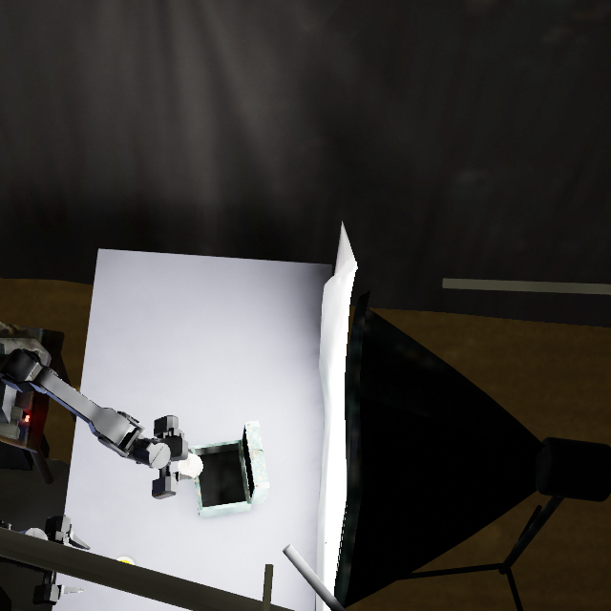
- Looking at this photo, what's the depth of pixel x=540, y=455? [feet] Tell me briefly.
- Roughly 9.7 feet from the viewpoint.
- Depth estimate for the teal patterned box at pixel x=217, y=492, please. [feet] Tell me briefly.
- Around 10.7 feet.
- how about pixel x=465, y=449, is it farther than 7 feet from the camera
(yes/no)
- yes
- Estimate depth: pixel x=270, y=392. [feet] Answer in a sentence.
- The camera is 11.1 feet from pixel x=270, y=392.
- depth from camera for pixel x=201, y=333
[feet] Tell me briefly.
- About 11.3 feet from the camera.
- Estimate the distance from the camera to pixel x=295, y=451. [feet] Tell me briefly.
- 10.9 feet.
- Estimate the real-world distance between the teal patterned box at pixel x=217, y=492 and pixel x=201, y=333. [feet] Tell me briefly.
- roughly 1.3 feet
